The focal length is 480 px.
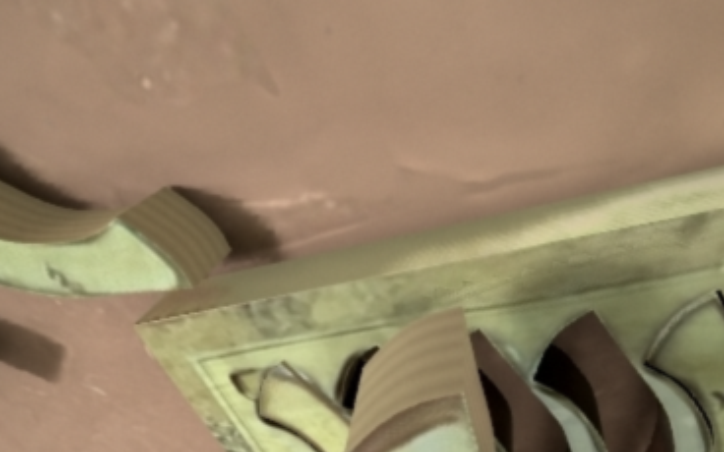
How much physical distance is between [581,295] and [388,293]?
1.79 inches

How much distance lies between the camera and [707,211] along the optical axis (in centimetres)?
8.7

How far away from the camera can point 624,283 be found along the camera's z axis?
10.0 centimetres

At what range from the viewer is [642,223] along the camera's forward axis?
0.093 meters

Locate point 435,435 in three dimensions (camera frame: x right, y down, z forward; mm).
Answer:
(12, 32, 71)

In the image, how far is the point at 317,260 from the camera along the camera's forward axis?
0.138 metres

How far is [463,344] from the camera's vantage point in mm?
74

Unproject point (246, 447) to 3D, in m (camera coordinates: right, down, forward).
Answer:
(-0.034, 0.070, 0.160)

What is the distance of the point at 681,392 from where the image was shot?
10.8 centimetres

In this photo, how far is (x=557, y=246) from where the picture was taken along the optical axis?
0.100 m

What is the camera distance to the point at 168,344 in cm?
14.5

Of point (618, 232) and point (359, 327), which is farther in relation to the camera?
point (359, 327)

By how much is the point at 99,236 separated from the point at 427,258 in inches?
3.18

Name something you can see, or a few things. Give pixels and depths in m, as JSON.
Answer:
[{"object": "curved numbered block", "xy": [435, 382], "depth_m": 0.070}]

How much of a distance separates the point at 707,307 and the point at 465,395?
70 mm

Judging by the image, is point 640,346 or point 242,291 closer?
point 640,346
